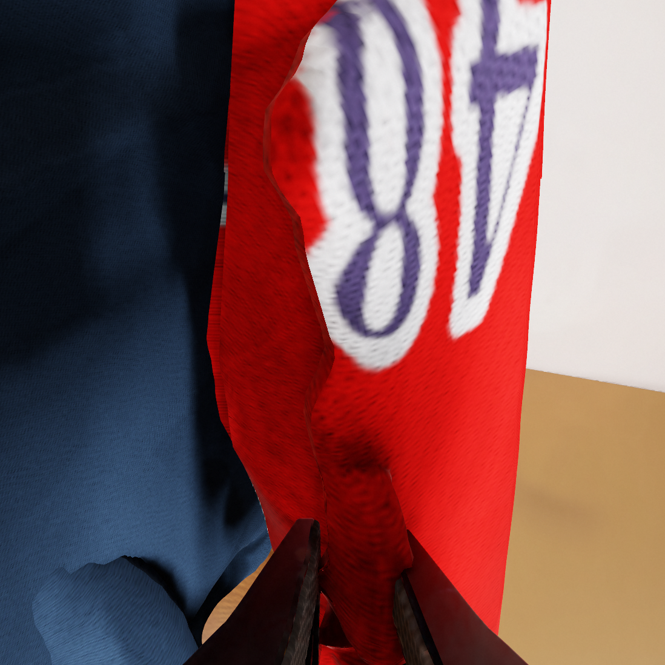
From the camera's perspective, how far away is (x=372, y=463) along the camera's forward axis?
0.242ft

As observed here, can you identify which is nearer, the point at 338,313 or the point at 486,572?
the point at 338,313

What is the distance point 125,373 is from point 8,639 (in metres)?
0.08

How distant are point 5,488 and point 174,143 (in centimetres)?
10.9

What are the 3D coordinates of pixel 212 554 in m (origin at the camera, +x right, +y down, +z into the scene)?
(-0.049, 0.090, 0.205)

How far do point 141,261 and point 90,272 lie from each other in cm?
1.7

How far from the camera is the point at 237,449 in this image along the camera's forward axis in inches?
5.33

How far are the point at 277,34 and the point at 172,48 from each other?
0.07 m

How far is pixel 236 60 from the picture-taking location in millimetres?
114

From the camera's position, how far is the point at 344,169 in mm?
58

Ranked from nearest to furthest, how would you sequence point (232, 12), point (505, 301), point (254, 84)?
1. point (505, 301)
2. point (254, 84)
3. point (232, 12)

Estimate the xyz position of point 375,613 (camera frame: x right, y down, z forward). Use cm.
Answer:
(0.6, 3.9, 7.1)

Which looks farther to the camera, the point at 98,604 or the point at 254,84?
the point at 98,604

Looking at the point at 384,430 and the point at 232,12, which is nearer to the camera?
the point at 384,430

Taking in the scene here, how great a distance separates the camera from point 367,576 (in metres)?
0.07

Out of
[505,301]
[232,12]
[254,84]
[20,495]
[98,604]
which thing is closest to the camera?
[505,301]

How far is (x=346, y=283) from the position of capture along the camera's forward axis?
0.212 feet

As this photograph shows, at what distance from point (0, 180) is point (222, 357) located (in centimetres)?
6.8

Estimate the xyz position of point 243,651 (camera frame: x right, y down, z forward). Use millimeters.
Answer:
(-9, 32, 51)

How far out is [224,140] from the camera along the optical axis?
0.17 m

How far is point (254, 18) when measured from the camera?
10.9 centimetres

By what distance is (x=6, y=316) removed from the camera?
0.13 metres

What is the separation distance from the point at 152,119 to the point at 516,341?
0.12 m
